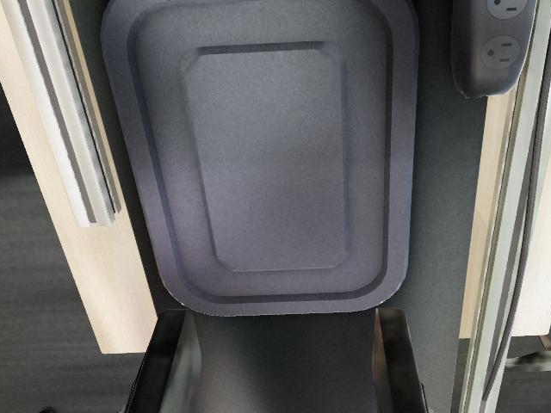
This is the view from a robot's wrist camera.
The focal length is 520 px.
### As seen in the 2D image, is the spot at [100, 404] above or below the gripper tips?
Below.

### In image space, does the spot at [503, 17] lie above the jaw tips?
Yes.

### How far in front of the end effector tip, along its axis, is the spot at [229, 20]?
38.6 cm.

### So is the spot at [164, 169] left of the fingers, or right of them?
Left.

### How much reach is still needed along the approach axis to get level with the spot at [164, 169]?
37.9 cm.

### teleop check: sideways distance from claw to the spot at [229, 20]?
6.9 cm left.

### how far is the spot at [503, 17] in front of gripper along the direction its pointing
33.4 cm.

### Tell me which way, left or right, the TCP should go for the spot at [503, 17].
Right.

